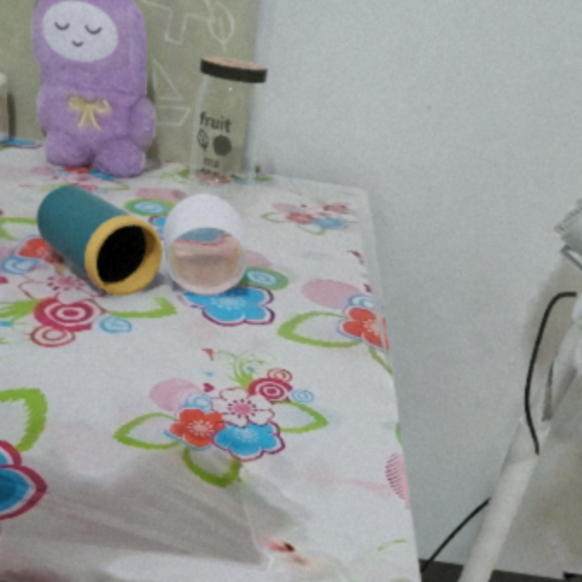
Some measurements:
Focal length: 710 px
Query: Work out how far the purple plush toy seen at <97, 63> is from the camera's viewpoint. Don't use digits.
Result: Eighty-four centimetres
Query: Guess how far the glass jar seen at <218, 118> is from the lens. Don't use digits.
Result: Eighty-one centimetres
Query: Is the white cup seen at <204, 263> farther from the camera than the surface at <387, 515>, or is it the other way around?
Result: The white cup seen at <204, 263>
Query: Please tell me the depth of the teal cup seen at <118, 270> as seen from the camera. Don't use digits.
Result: Sixty-one centimetres
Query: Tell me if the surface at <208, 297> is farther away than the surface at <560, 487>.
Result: Nope
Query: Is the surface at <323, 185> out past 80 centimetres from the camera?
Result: Yep
